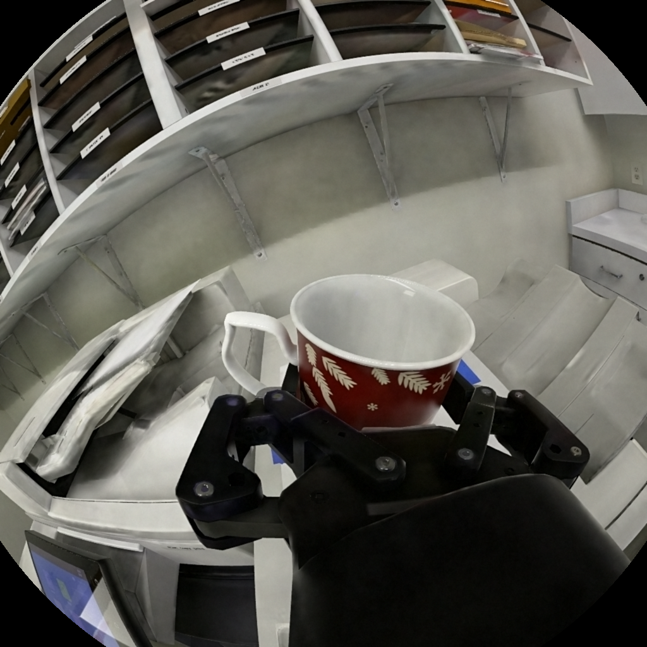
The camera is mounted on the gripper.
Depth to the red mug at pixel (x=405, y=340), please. 17.5 cm
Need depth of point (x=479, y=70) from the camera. 29.5 cm
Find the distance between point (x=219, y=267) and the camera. 67.8 cm
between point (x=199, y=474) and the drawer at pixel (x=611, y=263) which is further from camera the drawer at pixel (x=611, y=263)
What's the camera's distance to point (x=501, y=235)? 73.7 cm
